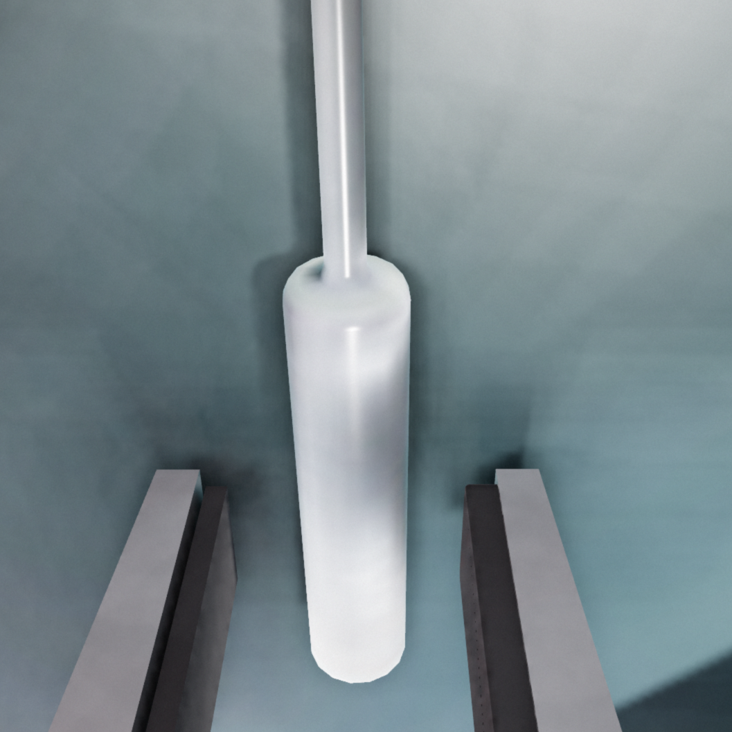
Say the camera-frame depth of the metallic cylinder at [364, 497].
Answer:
84 millimetres
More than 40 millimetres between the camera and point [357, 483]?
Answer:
Yes
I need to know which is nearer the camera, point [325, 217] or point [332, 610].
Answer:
Point [325, 217]
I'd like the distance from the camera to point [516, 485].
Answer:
87 millimetres
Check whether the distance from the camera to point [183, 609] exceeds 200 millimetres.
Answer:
No
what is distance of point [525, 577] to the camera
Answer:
77 millimetres
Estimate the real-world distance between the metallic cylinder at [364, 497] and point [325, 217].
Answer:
26 millimetres
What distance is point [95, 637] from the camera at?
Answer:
72 millimetres
